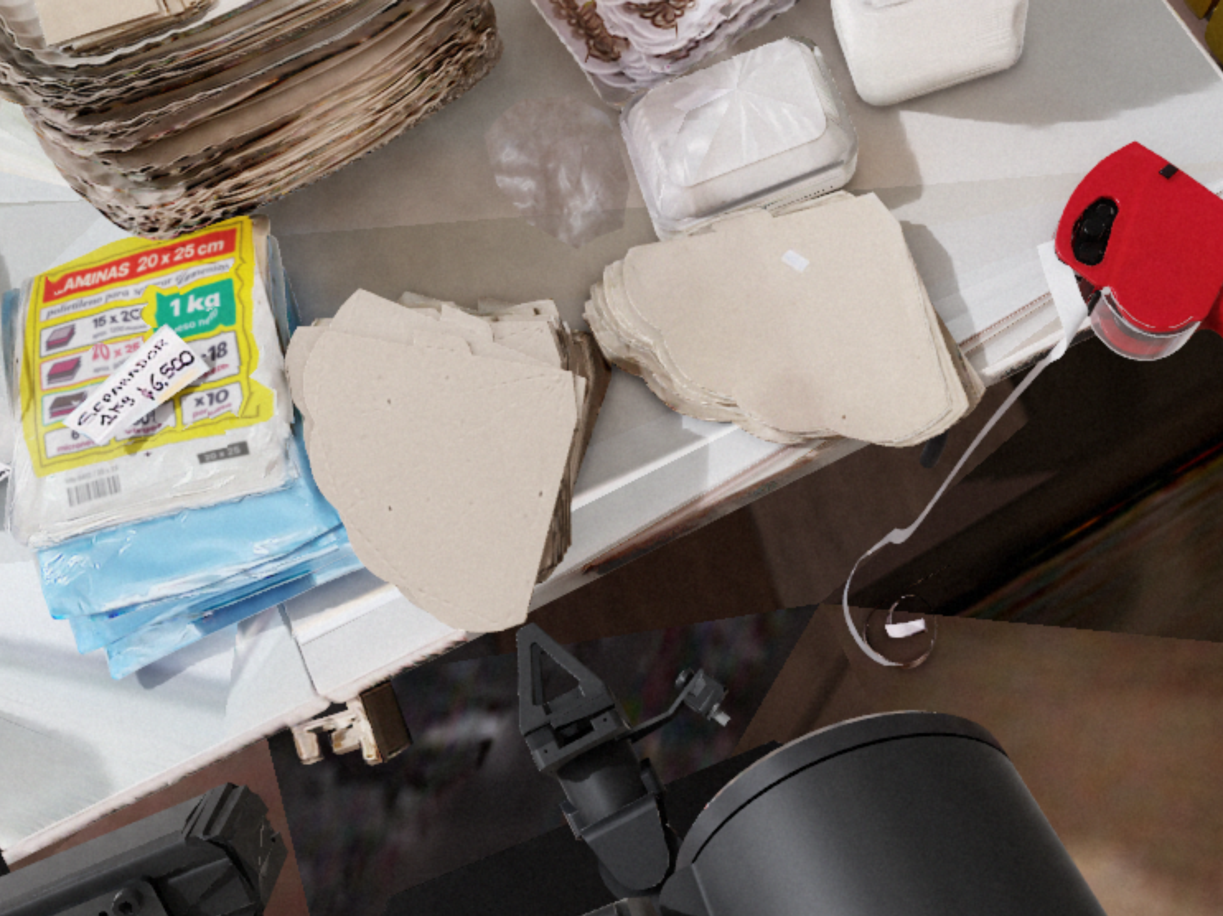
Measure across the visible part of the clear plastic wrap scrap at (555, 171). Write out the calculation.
Actual size ≈ 11.1 cm
Edge pixels: (502, 189), (619, 150)
Apparent size = √((619 − 502)² + (189 − 150)²) = 123 px
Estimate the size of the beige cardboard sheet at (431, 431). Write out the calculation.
Actual size ≈ 20.6 cm
Edge pixels: (392, 584), (456, 336)
Apparent size = √((456 − 392)² + (584 − 336)²) = 256 px
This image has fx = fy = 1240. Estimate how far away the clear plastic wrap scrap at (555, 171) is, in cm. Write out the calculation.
Depth = focal length × actual size / apparent size = 1240 × 11.1 / 123 = 111.9 cm
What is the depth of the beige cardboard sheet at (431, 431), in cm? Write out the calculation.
Depth = focal length × actual size / apparent size = 1240 × 20.6 / 256 = 99.8 cm
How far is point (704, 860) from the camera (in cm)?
38.7
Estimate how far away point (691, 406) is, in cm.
104.1
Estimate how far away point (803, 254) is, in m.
1.026
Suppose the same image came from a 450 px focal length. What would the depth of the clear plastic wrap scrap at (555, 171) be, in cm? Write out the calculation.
Depth = focal length × actual size / apparent size = 450 × 11.1 / 123 = 40.6 cm
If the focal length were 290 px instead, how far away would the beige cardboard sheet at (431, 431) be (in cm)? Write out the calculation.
Depth = focal length × actual size / apparent size = 290 × 20.6 / 256 = 23.3 cm
